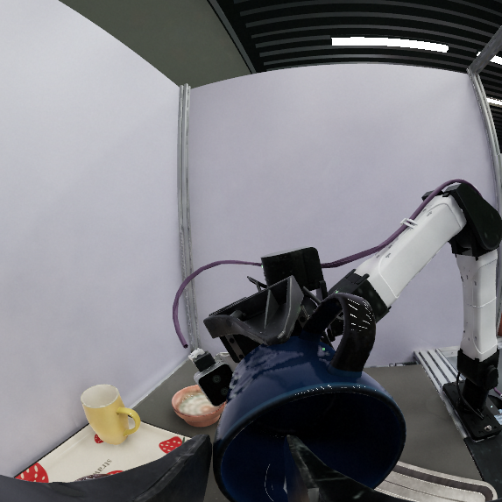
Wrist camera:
Input: Depth to the dark blue mug @ (354, 413), please.
Output: 13.2cm
Input: Which way should I jog the tool to line it up with the dark blue mug @ (354, 413), left or right?
Output: right
Input: Robot, how far forward along the tool axis is the surface at (344, 333) from your fingertips?
Output: 1.5cm
Input: Compared with the jaws, is the surface at (335, 286) on the left or the right?
Output: right
